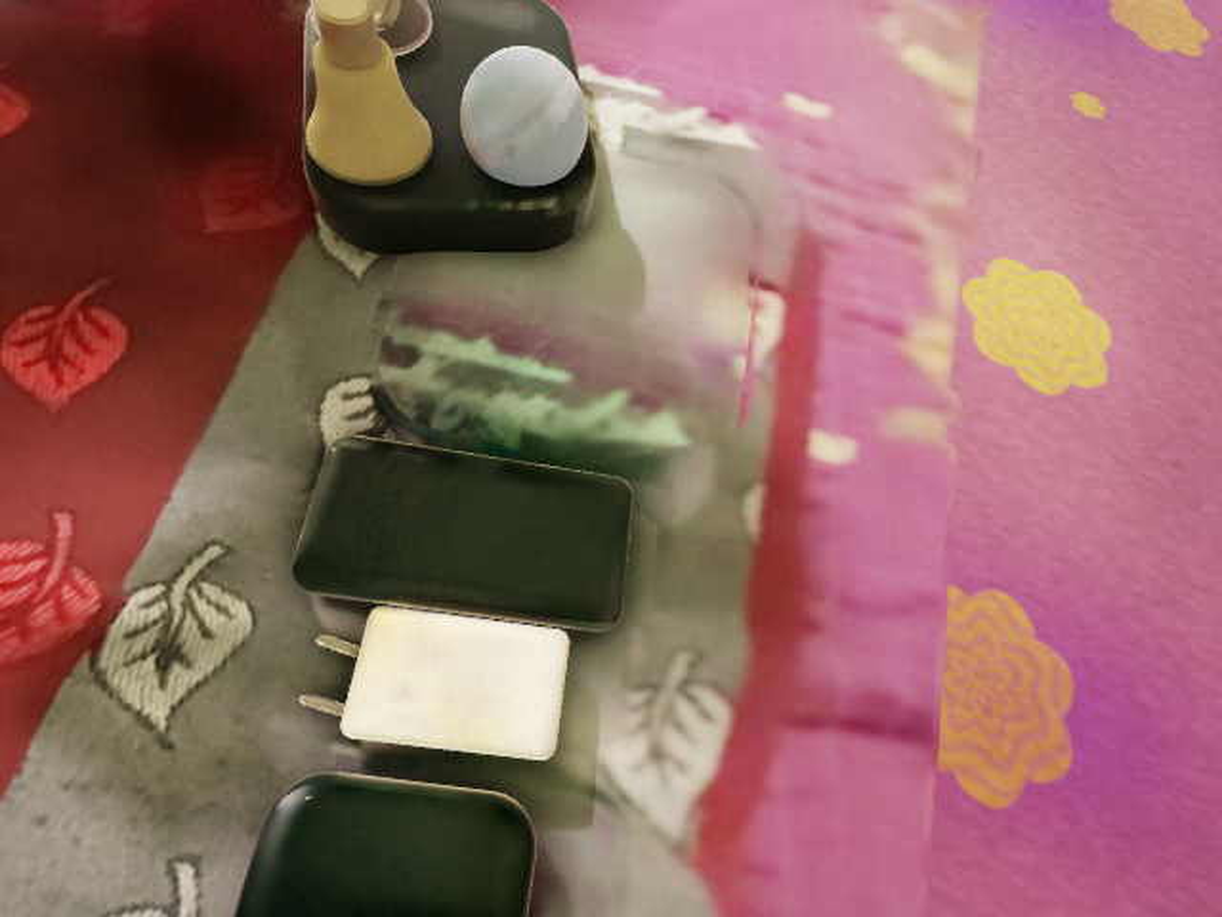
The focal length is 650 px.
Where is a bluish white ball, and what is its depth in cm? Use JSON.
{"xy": [539, 142], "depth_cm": 28.9}
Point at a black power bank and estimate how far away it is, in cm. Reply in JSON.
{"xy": [493, 539], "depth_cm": 25.8}
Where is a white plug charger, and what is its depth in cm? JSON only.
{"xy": [503, 681], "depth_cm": 23.1}
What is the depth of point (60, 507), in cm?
25.6
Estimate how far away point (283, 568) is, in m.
0.260
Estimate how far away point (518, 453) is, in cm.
29.1
